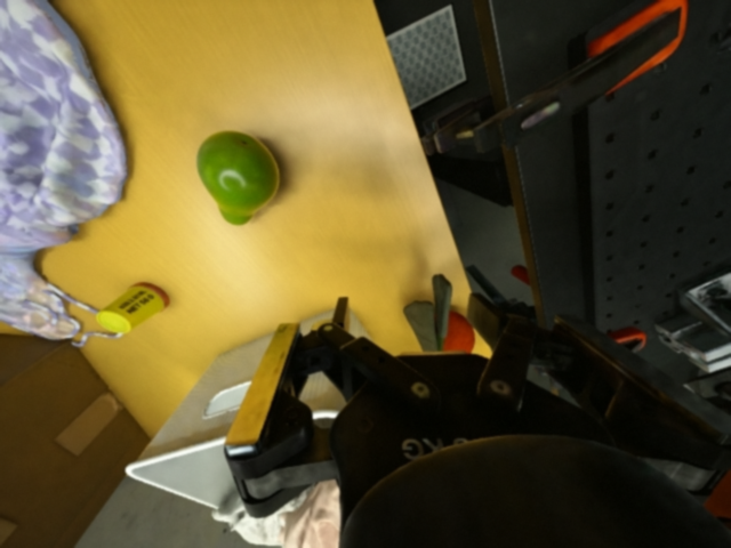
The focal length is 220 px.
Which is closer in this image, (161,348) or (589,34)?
(589,34)

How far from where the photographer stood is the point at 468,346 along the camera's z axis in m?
0.284

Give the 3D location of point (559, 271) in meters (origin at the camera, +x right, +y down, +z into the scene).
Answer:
(0.188, -0.003, 0.211)

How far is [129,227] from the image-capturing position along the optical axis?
0.884ft

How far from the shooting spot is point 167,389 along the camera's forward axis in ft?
1.448

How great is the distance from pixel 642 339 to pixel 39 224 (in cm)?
63.4

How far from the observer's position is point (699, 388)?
0.308 m

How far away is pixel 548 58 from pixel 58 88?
1.246 ft

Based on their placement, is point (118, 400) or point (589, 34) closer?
point (589, 34)

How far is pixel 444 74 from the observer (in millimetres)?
698

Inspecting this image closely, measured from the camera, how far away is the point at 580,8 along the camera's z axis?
0.404 ft

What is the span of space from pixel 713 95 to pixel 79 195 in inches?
20.33

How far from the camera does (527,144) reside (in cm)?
15.7

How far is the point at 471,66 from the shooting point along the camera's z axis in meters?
0.753

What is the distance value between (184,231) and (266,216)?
10.9cm

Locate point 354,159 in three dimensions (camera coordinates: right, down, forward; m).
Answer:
(-0.012, -0.123, 0.232)

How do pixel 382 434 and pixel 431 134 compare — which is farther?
pixel 431 134
